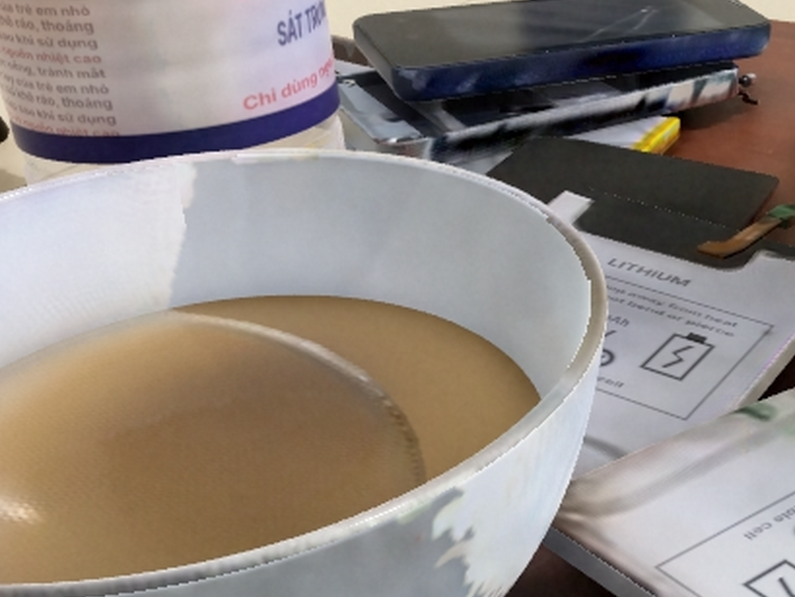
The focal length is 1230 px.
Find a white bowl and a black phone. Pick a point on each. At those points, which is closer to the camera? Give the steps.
White bowl: pixel (105, 533), depth ≈ 15.8 cm
Black phone: pixel (449, 45), depth ≈ 35.3 cm
Depths: 15.8 < 35.3
Closer: white bowl
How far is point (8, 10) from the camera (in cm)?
22.6
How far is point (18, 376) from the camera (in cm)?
19.2
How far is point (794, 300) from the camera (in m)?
0.251
